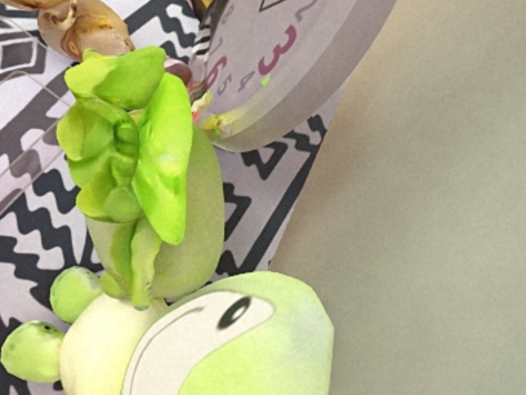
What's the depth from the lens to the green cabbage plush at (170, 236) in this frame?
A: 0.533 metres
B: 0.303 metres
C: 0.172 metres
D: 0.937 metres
C: 0.172 metres

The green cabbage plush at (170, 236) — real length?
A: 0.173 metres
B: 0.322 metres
A: 0.173 metres

